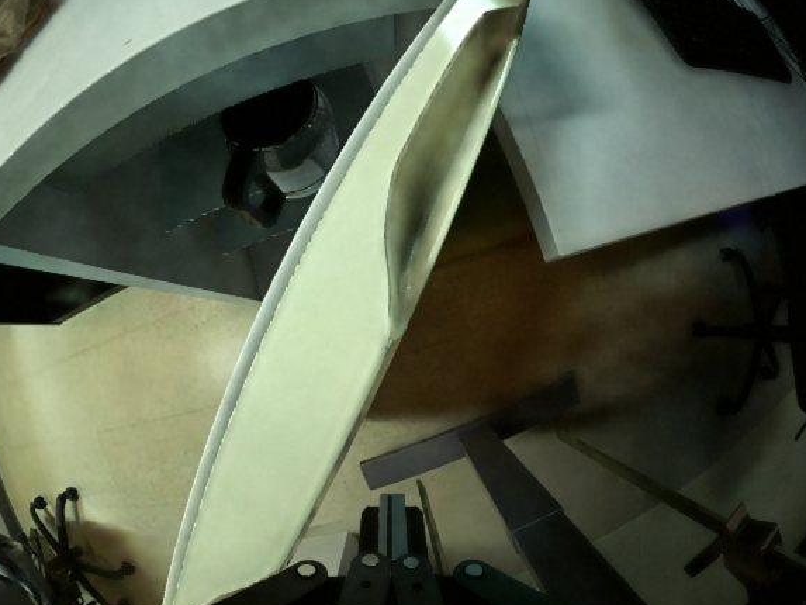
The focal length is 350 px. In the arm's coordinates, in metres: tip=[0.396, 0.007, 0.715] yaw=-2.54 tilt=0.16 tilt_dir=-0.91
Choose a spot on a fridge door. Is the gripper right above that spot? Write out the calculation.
Fridge door: at (404, 182)
Where the gripper would land: (393, 355)
Offset right in the picture ≈ 0.005 m
Offset up in the picture ≈ 0.131 m
Picture right, in the arm's axes = (cos(yaw), sin(yaw)) = (cos(-2.54), sin(-2.54)) = (-0.824, -0.566)
Picture up, in the arm's axes = (-sin(yaw), cos(yaw)) = (0.566, -0.824)
Move = offset right × picture right + offset up × picture up = 0.005 × (-0.824, -0.566) + 0.131 × (0.566, -0.824) = (0.070, -0.111) m
Goal = tip + move = (0.396, 0.007) + (0.070, -0.111) = (0.466, -0.104) m
Distance to move = √(0.070² + (-0.111)²) = 0.131 m
Lined up (within 0.02 m)? 0.131 ≥ 0.02, so no
